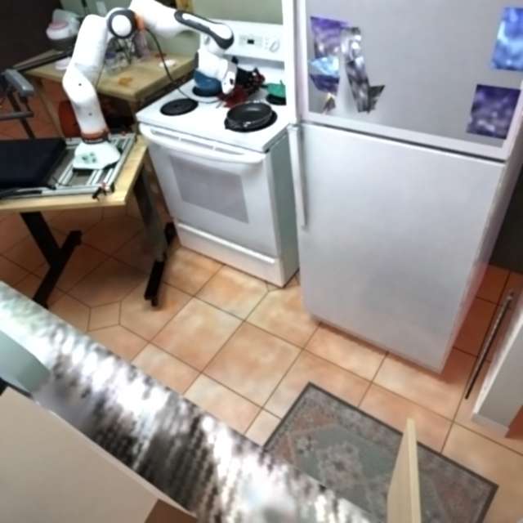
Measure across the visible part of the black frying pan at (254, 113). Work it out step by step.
True size ≈ 19.8 cm
Edges: (226, 116), (271, 113)
Size in pixels = sqrt((271 - 226)^2 + (116 - 113)^2) = 45 px
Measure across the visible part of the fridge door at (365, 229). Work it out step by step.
True size ≈ 66.0 cm
Edges: (295, 207), (474, 265)
Size in pixels = sqrt((474 - 295)^2 + (265 - 207)^2) = 188 px
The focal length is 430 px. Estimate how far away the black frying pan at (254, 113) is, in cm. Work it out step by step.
Distance from the camera = focal length * true size / size in pixels = 430 * 19.8 / 45 = 189.2 cm
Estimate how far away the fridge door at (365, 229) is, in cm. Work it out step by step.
Distance from the camera = focal length * true size / size in pixels = 430 * 66.0 / 188 = 151.0 cm
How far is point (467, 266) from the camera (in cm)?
142.8
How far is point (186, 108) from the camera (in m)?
2.093
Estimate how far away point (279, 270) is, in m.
2.301
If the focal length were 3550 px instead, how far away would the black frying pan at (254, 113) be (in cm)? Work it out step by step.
Distance from the camera = focal length * true size / size in pixels = 3550 * 19.8 / 45 = 1562.0 cm
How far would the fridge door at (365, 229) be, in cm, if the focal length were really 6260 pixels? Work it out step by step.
Distance from the camera = focal length * true size / size in pixels = 6260 * 66.0 / 188 = 2197.7 cm
